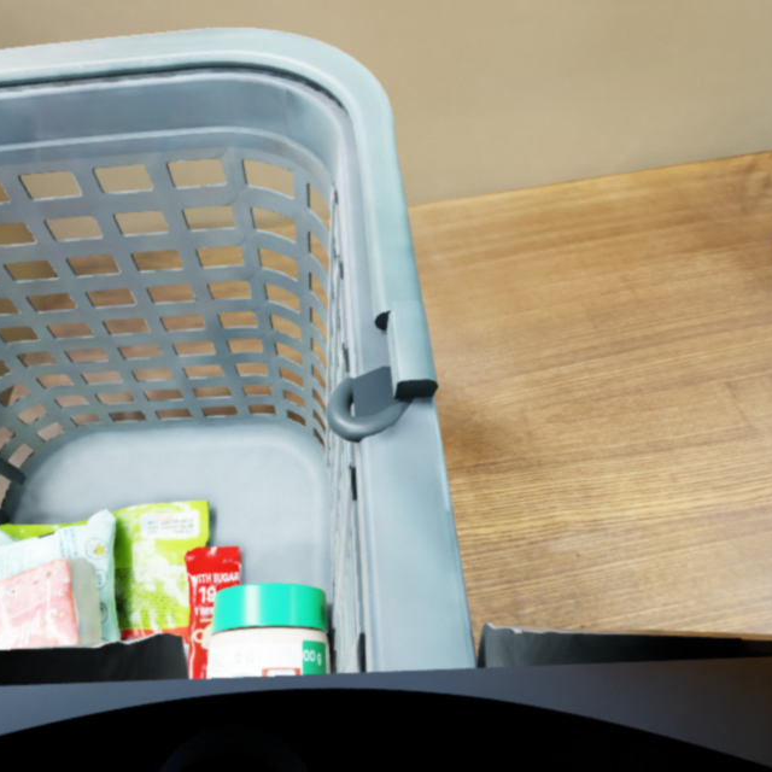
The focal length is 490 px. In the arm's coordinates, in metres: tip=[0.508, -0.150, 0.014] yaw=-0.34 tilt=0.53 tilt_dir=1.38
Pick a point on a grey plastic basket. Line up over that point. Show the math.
Grey plastic basket: at (384, 420)
Spot straight below the gripper: (348, 693)
Error right in the image ≈ 0.012 m
Error up in the image ≈ 0.044 m
Image right, in the arm's axes = (cos(yaw), sin(yaw)) = (cos(-0.34), sin(-0.34)) = (0.943, -0.333)
Image up, in the arm's axes = (-sin(yaw), cos(yaw)) = (0.333, 0.943)
Move = error right × image right + error up × image up = 0.012 × (0.943, -0.333) + 0.044 × (0.333, 0.943) = (0.026, 0.037) m
Goal = tip + move = (0.508, -0.150) + (0.026, 0.037) = (0.534, -0.113) m
Length of the move = √(0.026² + 0.037²) = 0.045 m
Lined up already (within 0.02 m)? 0.045 ≥ 0.02, so no
